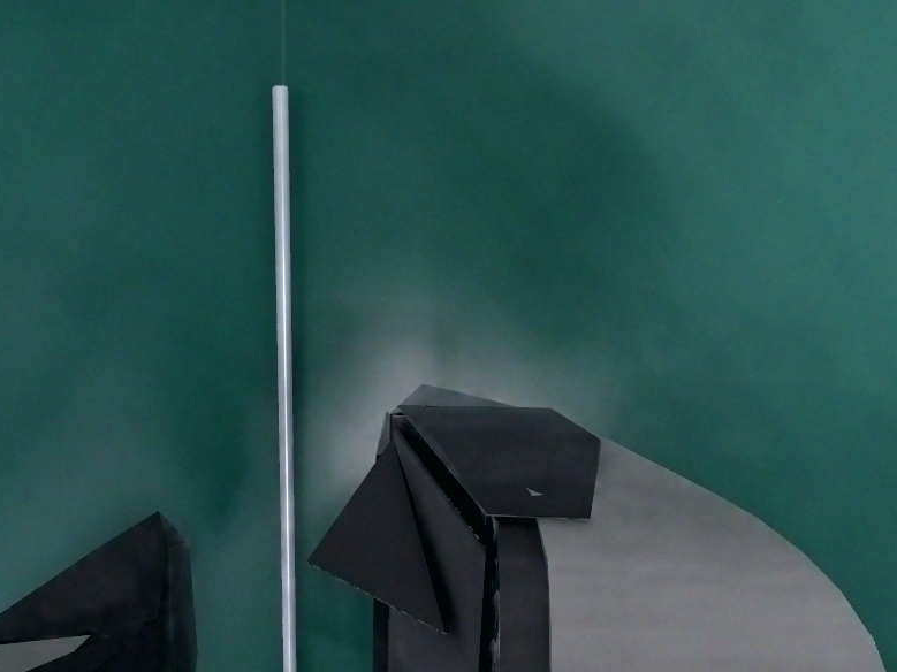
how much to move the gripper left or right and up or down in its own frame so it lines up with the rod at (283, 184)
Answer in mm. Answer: Move the gripper 1 millimetre right and 43 millimetres up.
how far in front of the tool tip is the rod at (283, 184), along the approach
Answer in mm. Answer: 11 millimetres.
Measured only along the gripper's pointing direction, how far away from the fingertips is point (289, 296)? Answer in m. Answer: Point (289, 296) is 0.011 metres ahead.
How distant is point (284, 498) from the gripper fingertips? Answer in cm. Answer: Looks like 1.3 centimetres.
